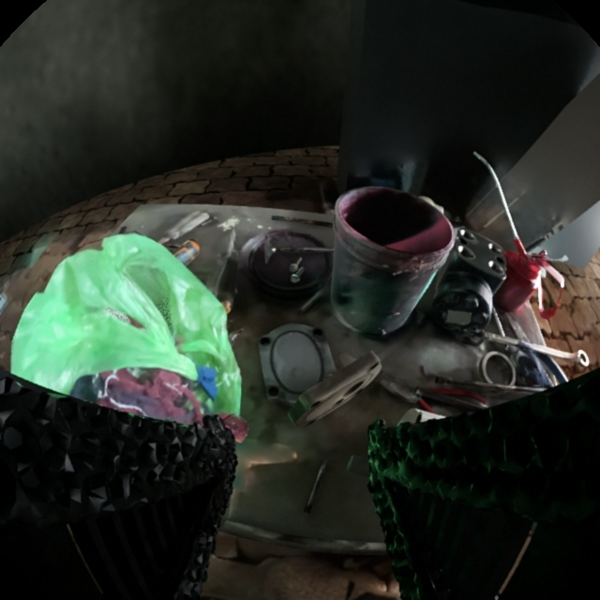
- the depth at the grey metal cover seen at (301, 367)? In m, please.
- Depth: 0.288 meters.
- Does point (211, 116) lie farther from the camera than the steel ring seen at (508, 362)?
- yes
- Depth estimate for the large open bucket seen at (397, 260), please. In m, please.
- Depth: 0.225 meters.
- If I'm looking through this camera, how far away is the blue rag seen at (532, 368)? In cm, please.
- It's 27.0 centimeters away.
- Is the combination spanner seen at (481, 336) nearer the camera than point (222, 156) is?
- yes
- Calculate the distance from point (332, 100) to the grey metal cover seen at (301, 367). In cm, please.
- I get 181.4 centimeters.
